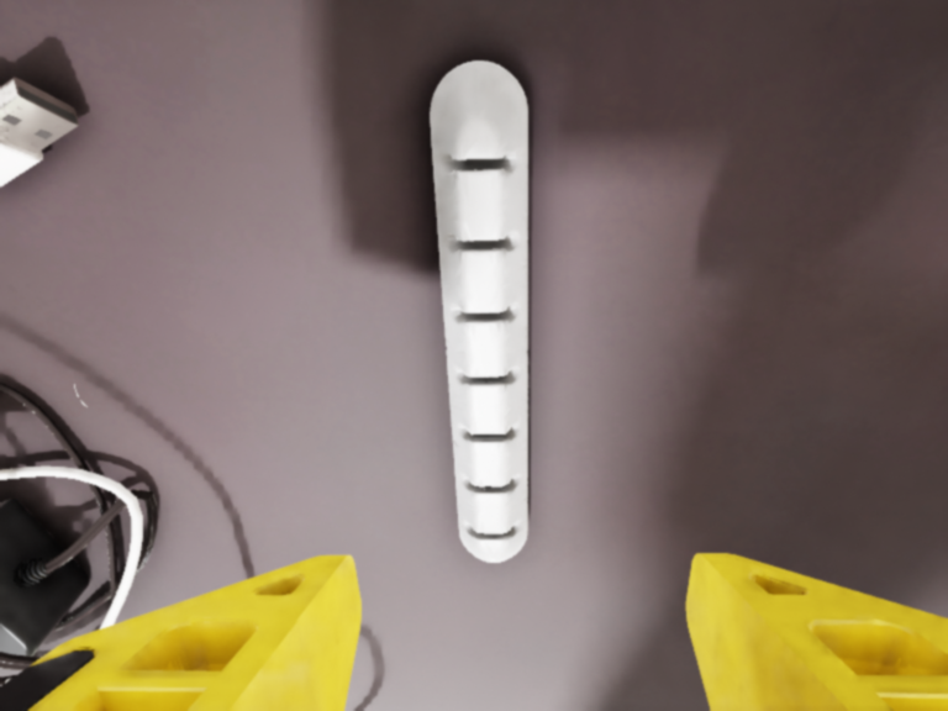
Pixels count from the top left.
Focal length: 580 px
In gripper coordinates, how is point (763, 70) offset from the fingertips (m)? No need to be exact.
Right 0.05 m / up 0.07 m / forward 0.06 m.
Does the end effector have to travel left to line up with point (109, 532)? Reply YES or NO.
YES.
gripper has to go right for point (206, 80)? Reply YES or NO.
NO.
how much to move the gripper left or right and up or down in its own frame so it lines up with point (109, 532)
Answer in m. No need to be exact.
Left 0.12 m / down 0.05 m.
